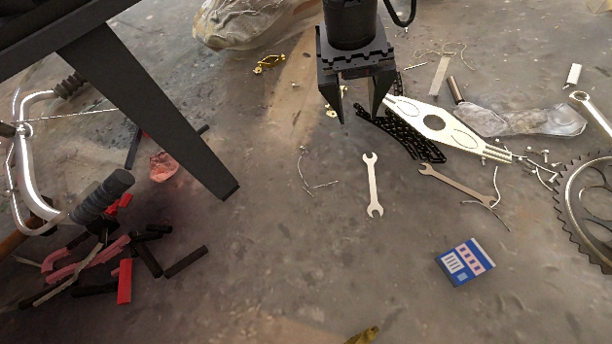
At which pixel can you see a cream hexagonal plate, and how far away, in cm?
(465, 138), 42.7 cm

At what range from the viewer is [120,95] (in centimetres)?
24.1

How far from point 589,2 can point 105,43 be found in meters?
0.85

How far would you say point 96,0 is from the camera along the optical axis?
0.593 feet

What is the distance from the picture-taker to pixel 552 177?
0.38 meters

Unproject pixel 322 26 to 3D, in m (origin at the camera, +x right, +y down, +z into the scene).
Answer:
(0.021, -0.184, 0.331)

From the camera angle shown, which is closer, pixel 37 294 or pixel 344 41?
pixel 344 41

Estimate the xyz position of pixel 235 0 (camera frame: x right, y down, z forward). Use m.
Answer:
(-0.146, -0.358, 0.546)

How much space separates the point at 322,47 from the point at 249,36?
34.5 cm

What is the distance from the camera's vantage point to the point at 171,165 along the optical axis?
485mm

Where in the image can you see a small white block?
(571, 75)

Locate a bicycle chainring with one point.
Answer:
(577, 215)

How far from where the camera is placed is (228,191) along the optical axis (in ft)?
1.44

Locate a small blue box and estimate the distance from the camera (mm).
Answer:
(463,259), 337 mm

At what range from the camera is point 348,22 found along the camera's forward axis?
0.886 feet

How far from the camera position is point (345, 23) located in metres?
0.27

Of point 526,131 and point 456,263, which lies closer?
point 456,263

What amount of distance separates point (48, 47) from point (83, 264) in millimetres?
355

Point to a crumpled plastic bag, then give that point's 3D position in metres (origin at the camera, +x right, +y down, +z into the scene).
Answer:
(478, 120), at (0.289, -0.088, 0.442)

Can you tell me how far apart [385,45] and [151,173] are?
0.45 m

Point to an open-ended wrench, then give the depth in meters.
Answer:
[374,201], 0.407 meters

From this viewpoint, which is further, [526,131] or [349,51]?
[526,131]

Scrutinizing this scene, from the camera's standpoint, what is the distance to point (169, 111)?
284 millimetres
